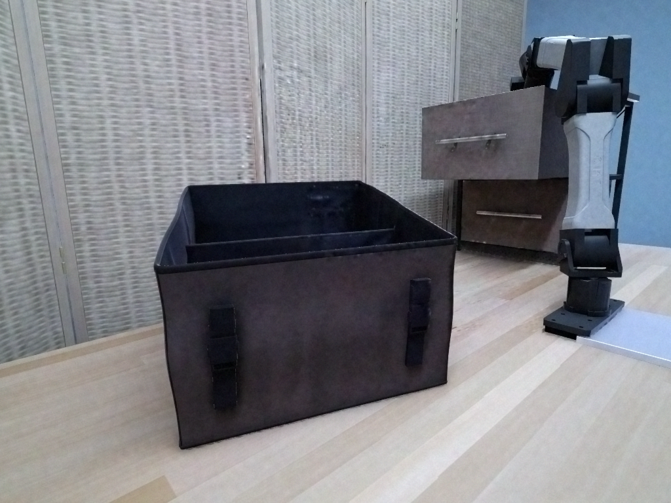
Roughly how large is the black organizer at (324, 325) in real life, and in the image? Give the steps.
Real size ≈ 31.7 cm
Edges: (163, 320), (453, 282)
Size in pixels = √((453 - 163)² + (320 - 282)²) = 292 px
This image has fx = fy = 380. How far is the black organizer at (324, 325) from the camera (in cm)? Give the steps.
Depth = focal length × real size / size in pixels = 380 × 31.7 / 292 = 41.3 cm
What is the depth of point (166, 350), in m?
0.354
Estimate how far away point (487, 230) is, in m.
1.209
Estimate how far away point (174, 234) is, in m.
0.449
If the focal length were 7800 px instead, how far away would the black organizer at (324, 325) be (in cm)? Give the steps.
Depth = focal length × real size / size in pixels = 7800 × 31.7 / 292 = 846.8 cm
